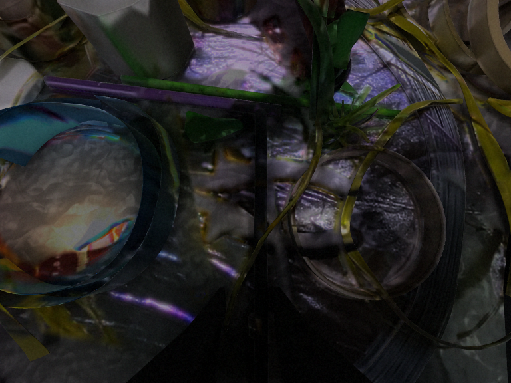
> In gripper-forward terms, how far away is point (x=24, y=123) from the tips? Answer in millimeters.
28
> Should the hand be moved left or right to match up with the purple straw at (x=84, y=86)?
left
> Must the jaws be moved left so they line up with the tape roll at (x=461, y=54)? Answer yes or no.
No.
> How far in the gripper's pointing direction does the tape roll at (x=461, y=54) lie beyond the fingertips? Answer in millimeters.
54
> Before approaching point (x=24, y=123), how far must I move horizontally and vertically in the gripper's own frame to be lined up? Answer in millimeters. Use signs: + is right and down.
(-121, -90)
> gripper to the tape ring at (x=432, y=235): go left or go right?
right
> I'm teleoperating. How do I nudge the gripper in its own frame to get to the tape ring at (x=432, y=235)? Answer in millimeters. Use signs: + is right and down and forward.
(103, -30, 10)
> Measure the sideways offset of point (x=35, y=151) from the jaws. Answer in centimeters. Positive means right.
-13.2
